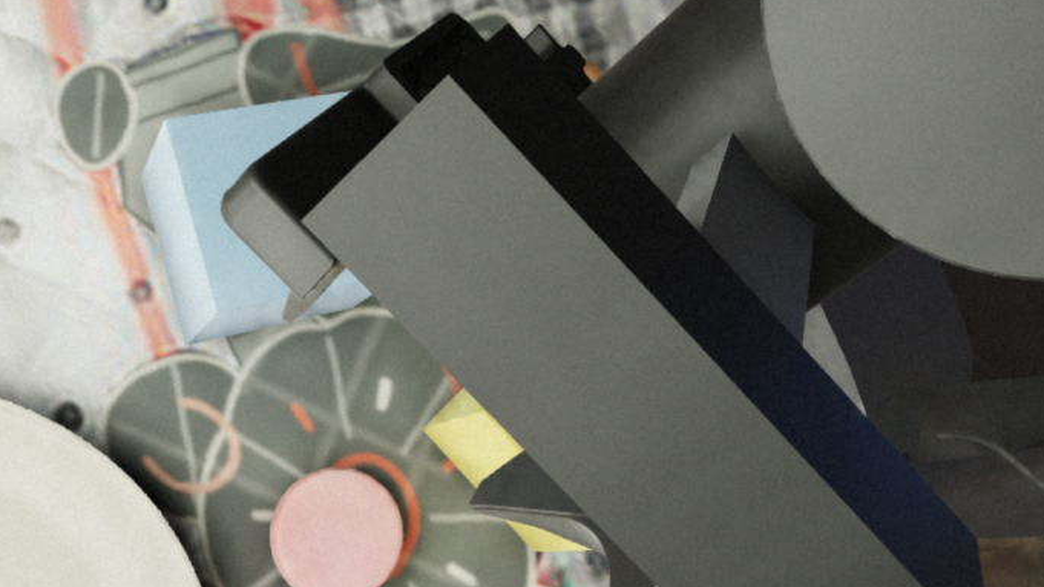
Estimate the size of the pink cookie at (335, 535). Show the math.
Physical size ≈ 4.5 cm
Edge pixels: (288, 583), (384, 487)
Size in the image = √((384 - 288)² + (583 - 487)²) = 136 px
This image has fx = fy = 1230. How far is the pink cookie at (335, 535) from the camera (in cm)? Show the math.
Depth = focal length · physical size / size in the image = 1230 · 4.5 / 136 = 40.7 cm
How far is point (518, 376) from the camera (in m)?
0.140
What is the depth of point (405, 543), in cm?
43.2
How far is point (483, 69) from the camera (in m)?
0.134
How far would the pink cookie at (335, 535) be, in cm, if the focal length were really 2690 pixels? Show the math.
Depth = focal length · physical size / size in the image = 2690 · 4.5 / 136 = 89.0 cm
